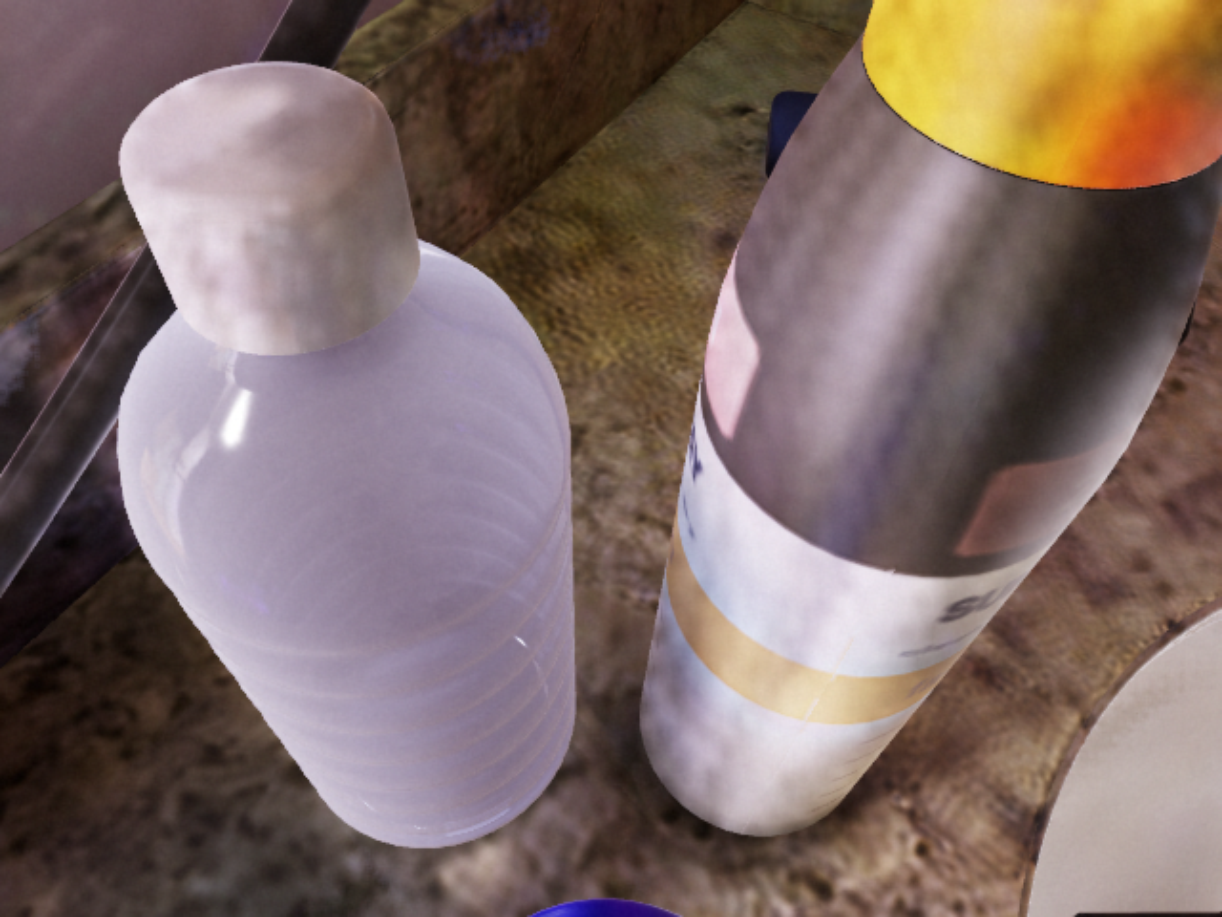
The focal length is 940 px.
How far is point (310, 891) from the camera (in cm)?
19.9
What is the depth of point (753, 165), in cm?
35.4
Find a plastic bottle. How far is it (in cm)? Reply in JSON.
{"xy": [369, 377], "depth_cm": 10.8}
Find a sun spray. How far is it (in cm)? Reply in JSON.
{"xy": [1033, 260], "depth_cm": 8.1}
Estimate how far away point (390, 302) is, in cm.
10.4
